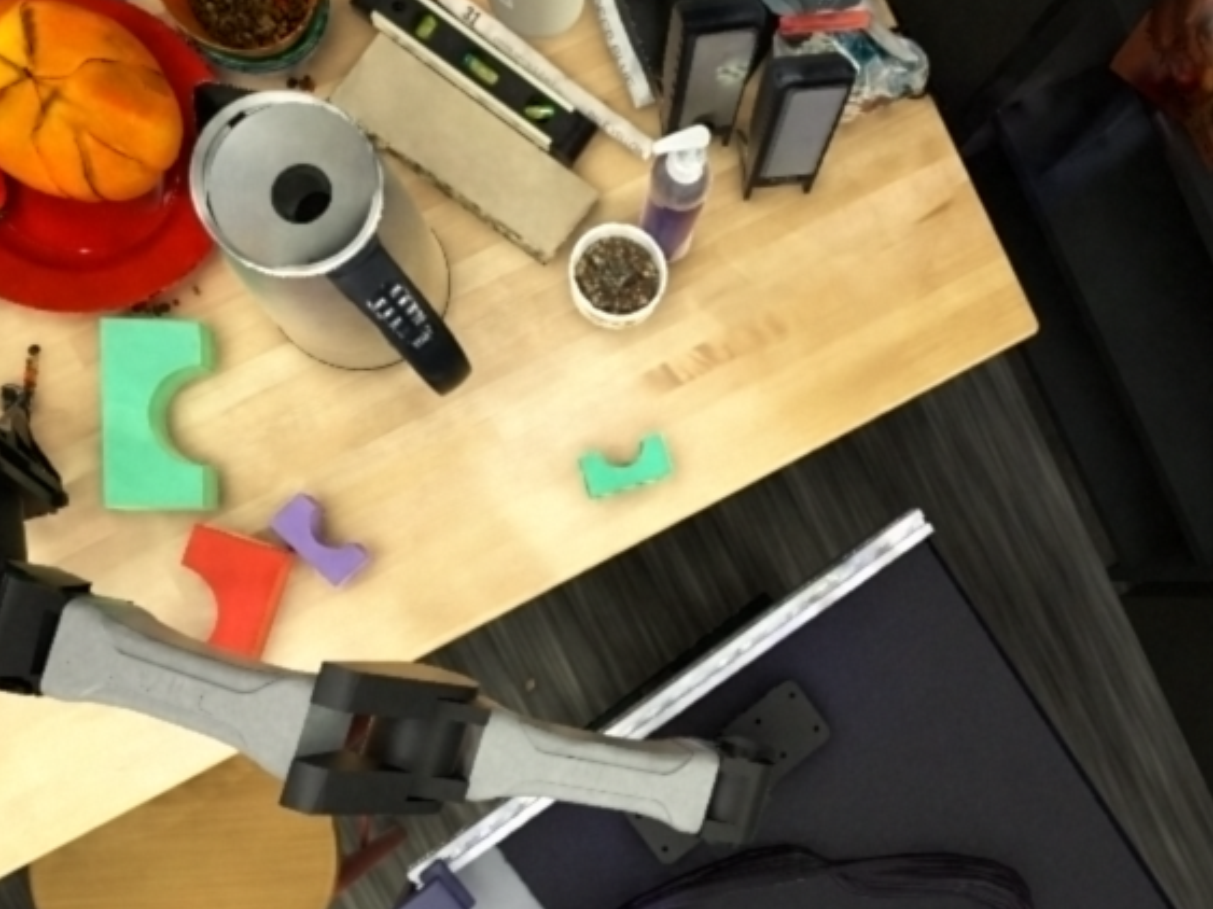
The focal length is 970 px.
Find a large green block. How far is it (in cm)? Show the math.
Position in the image: (130, 449)
Edge pixels: (157, 319), (160, 510)
Size in pixels = √((160 - 157)² + (510 - 319)²) = 191 px
Physical size ≈ 15.3 cm
Distance = focal length × physical size / size in pixels = 970 × 15.3 / 191 = 77.7 cm
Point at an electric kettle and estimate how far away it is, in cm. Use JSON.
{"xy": [291, 235], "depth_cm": 60.2}
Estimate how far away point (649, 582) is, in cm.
185.5
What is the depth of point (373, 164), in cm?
61.3
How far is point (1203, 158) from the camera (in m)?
1.316
